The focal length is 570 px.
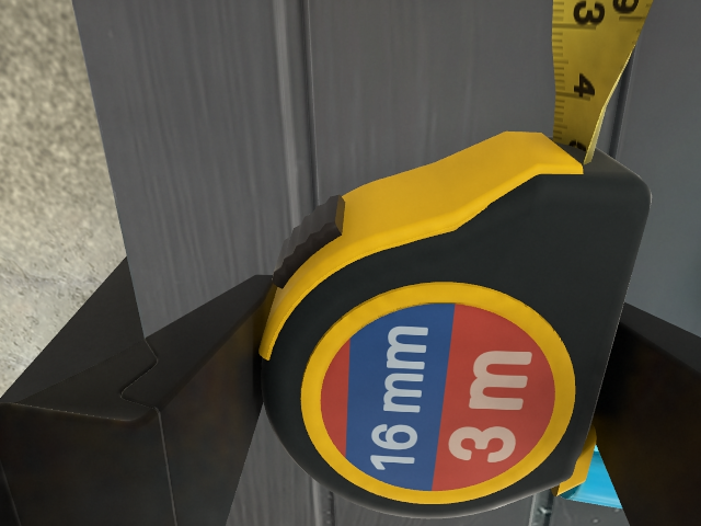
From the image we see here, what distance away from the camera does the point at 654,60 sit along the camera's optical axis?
141mm

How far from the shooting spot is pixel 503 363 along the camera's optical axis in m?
0.085

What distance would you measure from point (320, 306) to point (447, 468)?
36mm

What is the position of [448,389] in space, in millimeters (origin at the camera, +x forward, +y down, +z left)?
(87, 19, -15)

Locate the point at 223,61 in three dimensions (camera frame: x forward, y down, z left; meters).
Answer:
(0.144, -0.050, 0.032)

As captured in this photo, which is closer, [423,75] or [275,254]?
[423,75]

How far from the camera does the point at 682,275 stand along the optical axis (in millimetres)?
166

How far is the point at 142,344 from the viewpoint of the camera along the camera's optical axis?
7.4 centimetres

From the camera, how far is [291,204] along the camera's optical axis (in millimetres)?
160

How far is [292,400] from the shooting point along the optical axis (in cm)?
9.0

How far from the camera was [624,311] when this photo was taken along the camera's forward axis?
93 millimetres

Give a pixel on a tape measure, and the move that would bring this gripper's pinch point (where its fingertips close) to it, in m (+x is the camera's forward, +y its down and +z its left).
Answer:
[447, 270], offset (-0.032, -0.007, -0.002)

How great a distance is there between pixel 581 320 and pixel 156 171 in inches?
4.68

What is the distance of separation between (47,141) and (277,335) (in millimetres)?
961

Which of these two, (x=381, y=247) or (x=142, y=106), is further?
(x=142, y=106)

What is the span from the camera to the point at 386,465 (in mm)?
94

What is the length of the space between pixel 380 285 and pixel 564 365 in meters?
0.030

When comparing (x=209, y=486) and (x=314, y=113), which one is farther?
(x=314, y=113)
